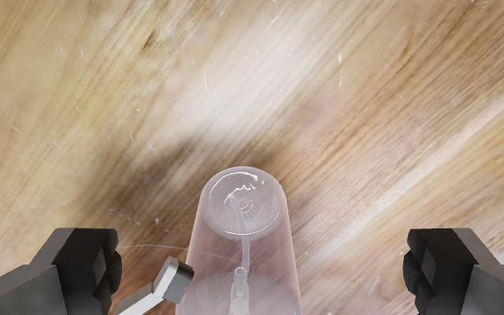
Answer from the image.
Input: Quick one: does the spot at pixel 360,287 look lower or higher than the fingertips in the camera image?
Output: lower
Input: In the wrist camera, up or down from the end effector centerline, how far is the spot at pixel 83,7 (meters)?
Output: 0.042 up
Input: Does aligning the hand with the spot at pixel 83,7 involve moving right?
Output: no
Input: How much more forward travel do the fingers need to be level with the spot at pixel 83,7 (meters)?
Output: 0.212
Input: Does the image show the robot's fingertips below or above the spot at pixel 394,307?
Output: above
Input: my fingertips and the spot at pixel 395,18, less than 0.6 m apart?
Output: yes
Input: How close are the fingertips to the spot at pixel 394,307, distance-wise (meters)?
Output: 0.329
